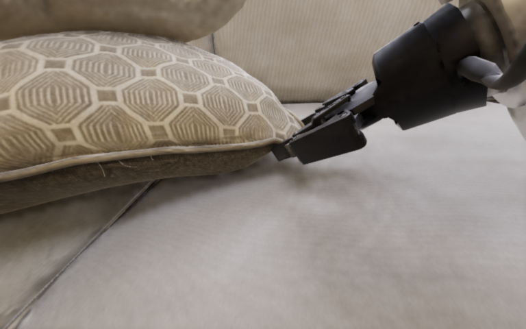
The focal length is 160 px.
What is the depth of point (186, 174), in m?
0.207
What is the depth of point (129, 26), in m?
0.201
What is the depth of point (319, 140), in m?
0.135
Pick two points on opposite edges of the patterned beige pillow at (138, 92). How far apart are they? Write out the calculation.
Real span ≈ 17.5 cm
Endpoints: (127, 32), (154, 179)
Span in the image = sqrt((154 - 127)^2 + (179 - 32)^2) = 149 px
